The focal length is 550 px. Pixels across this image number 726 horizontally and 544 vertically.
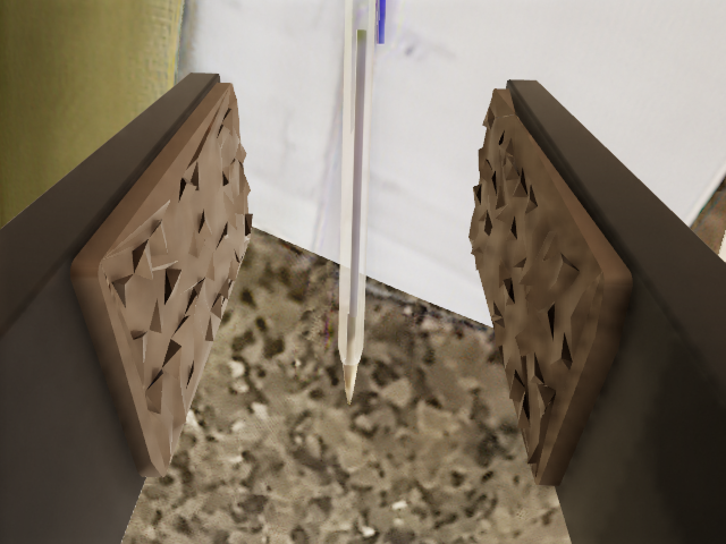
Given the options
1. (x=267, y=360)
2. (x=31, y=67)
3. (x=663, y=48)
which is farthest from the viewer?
(x=267, y=360)

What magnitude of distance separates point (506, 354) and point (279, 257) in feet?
0.399

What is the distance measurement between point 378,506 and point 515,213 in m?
0.173

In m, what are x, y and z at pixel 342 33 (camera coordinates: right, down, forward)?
(-0.006, -0.066, 0.151)

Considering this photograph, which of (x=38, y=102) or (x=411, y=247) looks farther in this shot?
(x=411, y=247)

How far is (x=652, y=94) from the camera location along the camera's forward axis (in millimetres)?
157

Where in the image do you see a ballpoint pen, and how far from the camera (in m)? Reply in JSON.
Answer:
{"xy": [356, 134], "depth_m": 0.153}

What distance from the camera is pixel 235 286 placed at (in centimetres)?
17.8

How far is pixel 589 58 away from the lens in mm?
154

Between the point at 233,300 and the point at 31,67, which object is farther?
the point at 233,300

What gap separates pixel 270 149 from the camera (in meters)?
0.161

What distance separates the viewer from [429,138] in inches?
6.34

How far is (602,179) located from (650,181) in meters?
0.134

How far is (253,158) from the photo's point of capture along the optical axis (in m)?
0.162

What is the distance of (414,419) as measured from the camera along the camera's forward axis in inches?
7.65

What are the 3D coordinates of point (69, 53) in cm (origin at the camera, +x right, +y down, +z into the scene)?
(-6.9, -5.2, 13.1)

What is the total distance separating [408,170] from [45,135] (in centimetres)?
9.6

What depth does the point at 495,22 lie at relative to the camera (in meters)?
0.151
